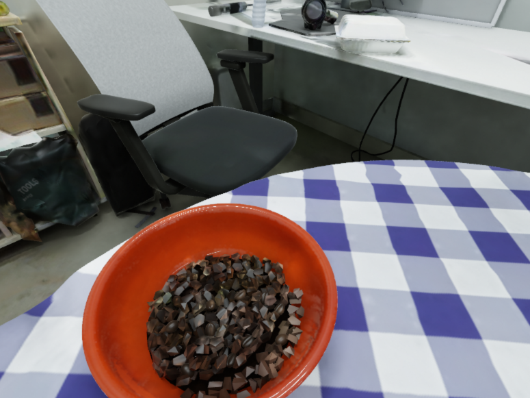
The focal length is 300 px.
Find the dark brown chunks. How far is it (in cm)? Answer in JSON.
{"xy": [245, 275], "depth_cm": 25.6}
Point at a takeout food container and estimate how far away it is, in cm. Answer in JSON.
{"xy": [361, 39], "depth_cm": 81.7}
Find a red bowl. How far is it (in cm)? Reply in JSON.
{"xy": [139, 386], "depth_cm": 17.2}
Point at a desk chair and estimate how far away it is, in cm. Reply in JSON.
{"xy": [117, 46], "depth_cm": 96.9}
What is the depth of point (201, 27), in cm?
162.9
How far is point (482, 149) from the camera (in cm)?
141.4
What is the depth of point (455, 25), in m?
1.19
